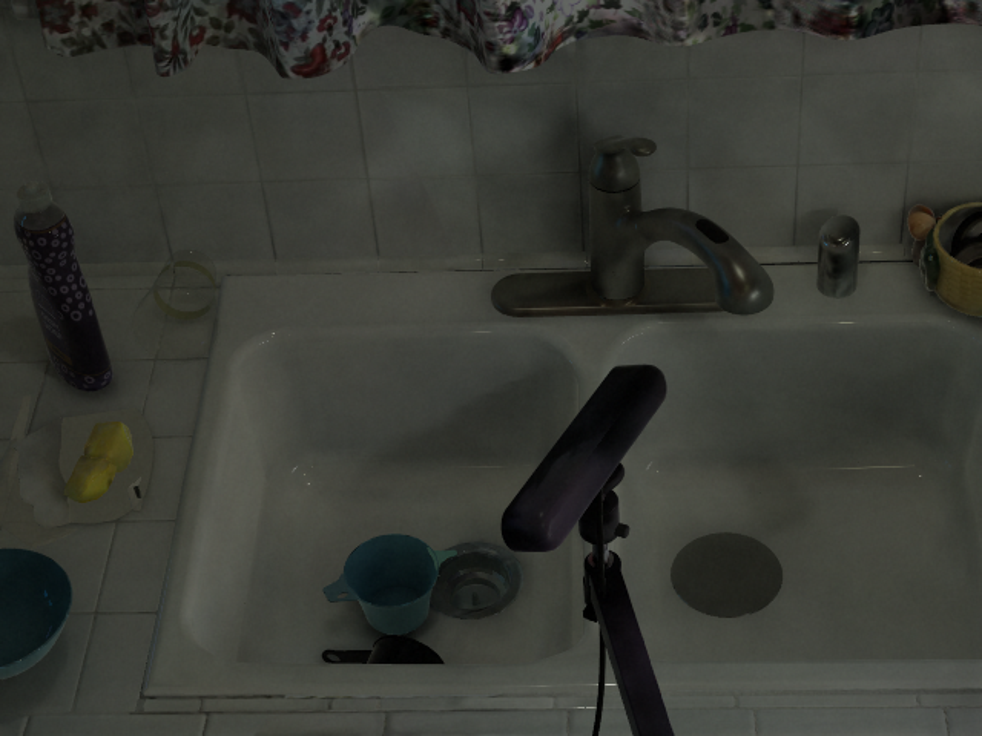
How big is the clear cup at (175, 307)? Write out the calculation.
Actual span ≈ 12.1 cm
Opposite edges: (175, 253), (175, 364)
Span in pixels = 364 − 253 = 111 px
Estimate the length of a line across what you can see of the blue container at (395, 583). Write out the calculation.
Actual span ≈ 9.4 cm
Opposite edges: (367, 619), (407, 535)
Span in pixels = √((407 − 367)² + (619 − 535)²) = 93 px
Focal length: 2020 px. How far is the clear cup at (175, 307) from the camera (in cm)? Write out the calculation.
Distance = focal length × actual span ÷ span in pixels = 2020 × 12.1 ÷ 111 = 220.2 cm
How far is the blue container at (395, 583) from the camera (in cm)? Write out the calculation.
Distance = focal length × actual span ÷ span in pixels = 2020 × 9.4 ÷ 93 = 204.2 cm
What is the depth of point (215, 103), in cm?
202.2
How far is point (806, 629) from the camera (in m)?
2.020
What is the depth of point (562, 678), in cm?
174.0
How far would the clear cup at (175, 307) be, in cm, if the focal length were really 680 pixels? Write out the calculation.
Distance = focal length × actual span ÷ span in pixels = 680 × 12.1 ÷ 111 = 74.1 cm
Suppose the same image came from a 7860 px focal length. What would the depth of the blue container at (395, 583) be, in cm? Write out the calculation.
Distance = focal length × actual span ÷ span in pixels = 7860 × 9.4 ÷ 93 = 794.5 cm
